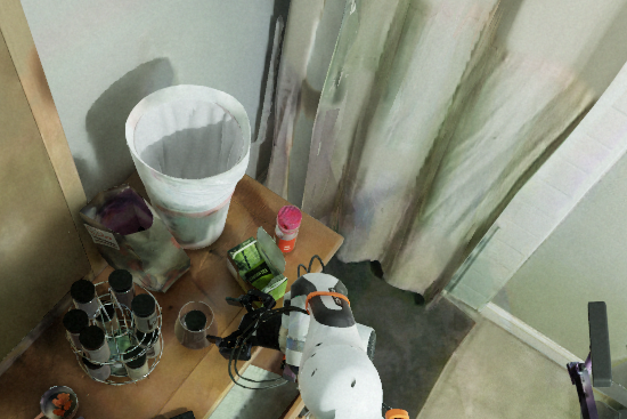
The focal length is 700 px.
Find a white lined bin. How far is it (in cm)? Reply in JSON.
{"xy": [193, 142], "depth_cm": 153.6}
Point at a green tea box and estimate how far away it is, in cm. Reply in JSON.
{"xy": [249, 276], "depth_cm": 156.4}
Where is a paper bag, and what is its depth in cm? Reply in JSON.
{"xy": [149, 265], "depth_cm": 145.4}
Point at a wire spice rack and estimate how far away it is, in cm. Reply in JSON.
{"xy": [122, 344], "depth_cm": 150.0}
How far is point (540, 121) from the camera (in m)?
1.687
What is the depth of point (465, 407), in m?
2.541
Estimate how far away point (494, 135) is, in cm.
178.5
